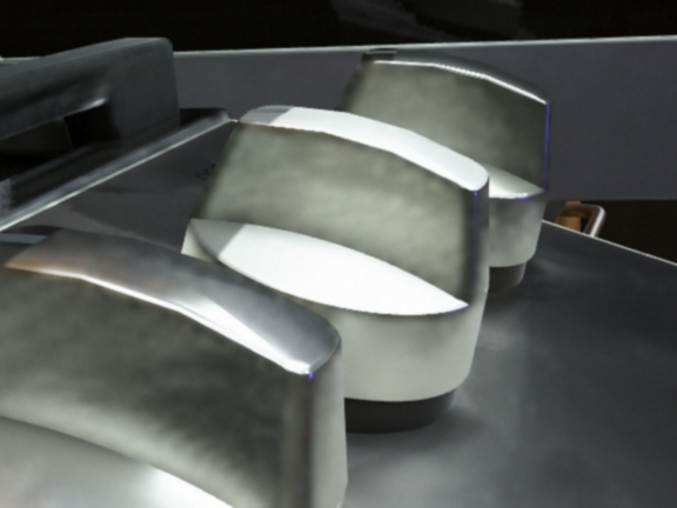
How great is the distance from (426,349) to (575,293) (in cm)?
8.9

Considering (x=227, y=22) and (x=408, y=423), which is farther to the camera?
(x=227, y=22)

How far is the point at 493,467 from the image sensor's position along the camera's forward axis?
19.1cm

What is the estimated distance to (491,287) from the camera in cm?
25.7

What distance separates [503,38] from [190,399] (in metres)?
0.330

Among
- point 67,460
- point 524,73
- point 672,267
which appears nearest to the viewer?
point 67,460

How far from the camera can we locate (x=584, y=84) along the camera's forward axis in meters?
0.435

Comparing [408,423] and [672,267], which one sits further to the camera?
[672,267]

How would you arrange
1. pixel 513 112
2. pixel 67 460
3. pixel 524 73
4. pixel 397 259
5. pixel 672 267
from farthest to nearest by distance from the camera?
pixel 524 73 → pixel 672 267 → pixel 513 112 → pixel 397 259 → pixel 67 460

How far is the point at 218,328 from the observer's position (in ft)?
0.405

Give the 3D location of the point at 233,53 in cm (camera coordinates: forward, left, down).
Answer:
(44.6, 3.7, -7.0)

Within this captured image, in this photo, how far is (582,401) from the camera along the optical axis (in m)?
0.220

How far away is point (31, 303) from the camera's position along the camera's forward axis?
12.7cm

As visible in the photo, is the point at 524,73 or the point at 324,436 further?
the point at 524,73

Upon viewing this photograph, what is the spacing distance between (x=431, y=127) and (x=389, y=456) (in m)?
0.090

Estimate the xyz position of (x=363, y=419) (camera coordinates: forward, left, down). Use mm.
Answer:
(190, -4, 25)

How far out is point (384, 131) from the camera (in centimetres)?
19.7

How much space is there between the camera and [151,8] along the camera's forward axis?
0.448 meters

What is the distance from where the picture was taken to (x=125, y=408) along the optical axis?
0.127 metres

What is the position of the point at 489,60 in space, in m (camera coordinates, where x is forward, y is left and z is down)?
(0.436, -0.052, -0.066)

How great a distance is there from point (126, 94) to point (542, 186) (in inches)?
4.10

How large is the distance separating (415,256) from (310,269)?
0.017m

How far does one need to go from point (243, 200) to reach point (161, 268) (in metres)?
0.068
